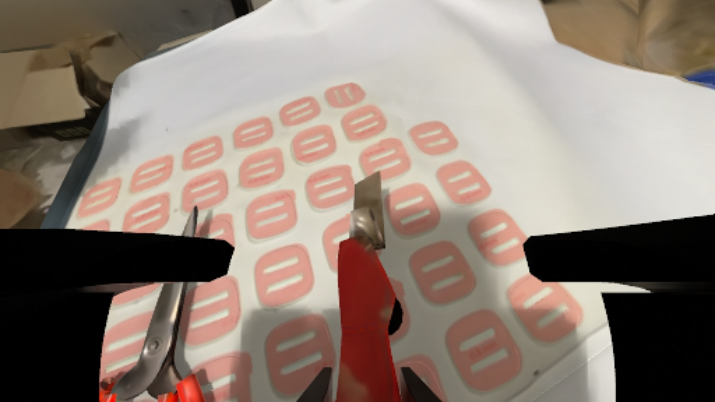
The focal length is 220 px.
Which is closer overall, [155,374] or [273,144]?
[155,374]

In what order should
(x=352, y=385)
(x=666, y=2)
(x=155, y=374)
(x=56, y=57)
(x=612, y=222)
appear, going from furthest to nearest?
(x=56, y=57)
(x=666, y=2)
(x=612, y=222)
(x=155, y=374)
(x=352, y=385)

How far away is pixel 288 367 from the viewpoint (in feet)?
0.455

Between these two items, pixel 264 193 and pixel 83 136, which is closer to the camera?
pixel 264 193

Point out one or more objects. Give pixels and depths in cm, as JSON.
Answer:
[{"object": "red utility knife", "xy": [374, 306], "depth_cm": 9.6}]

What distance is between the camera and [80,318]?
1.1 cm

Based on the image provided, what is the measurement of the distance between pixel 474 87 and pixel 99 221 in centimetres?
39.4

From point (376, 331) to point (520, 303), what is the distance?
0.398 feet

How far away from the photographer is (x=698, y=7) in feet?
0.736

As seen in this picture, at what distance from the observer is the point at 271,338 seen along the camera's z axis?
0.145m

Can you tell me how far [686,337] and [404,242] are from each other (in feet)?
0.536

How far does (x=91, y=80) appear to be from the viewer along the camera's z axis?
2.777 ft

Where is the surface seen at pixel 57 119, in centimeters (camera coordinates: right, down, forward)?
(-103.6, -28.2, 76.8)

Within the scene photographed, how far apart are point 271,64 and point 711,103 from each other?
433mm

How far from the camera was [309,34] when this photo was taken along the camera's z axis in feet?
1.050

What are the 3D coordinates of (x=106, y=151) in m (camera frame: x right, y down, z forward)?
(-0.294, -0.058, 0.260)

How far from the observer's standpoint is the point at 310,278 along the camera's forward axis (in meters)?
0.161

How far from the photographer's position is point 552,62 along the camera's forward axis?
0.884ft
